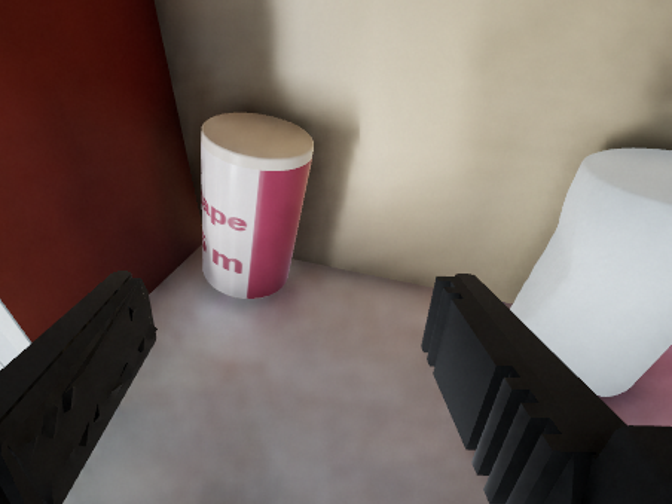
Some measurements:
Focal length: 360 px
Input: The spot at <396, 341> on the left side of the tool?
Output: No
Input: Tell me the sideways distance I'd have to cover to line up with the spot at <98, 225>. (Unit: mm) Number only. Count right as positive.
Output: -73
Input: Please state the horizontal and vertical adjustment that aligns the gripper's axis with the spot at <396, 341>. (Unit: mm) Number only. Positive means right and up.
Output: [39, -49]
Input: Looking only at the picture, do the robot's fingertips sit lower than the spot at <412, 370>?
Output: No
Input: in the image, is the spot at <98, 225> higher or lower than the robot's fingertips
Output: Higher
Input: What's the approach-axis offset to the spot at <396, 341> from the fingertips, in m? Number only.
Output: 0.055
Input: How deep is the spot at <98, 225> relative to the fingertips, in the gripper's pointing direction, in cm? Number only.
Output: 6.6
